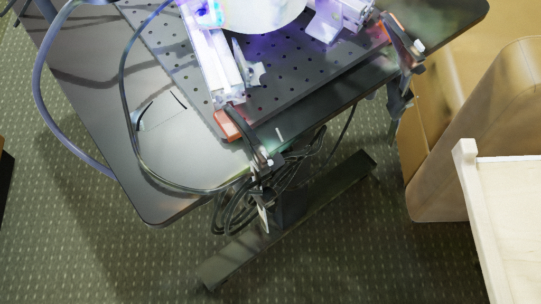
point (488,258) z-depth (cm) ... 49
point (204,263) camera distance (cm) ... 112
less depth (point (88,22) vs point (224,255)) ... point (88,22)
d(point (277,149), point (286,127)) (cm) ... 3
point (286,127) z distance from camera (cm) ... 54
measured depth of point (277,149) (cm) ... 52
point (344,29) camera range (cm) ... 60
